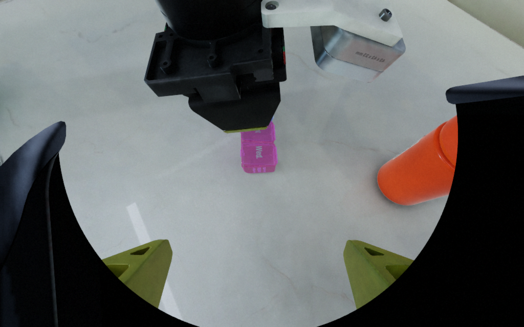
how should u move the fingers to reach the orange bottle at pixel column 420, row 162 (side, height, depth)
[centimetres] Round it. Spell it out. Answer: Right thirteen centimetres / up one centimetre / forward seven centimetres
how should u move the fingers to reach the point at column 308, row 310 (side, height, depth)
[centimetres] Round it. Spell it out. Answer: Right five centimetres / down twelve centimetres / forward two centimetres
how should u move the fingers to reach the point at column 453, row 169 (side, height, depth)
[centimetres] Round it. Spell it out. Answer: Right fourteen centimetres / up two centimetres / forward five centimetres
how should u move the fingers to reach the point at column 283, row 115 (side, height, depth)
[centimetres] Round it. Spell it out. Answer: Right three centimetres / up one centimetre / forward twenty centimetres
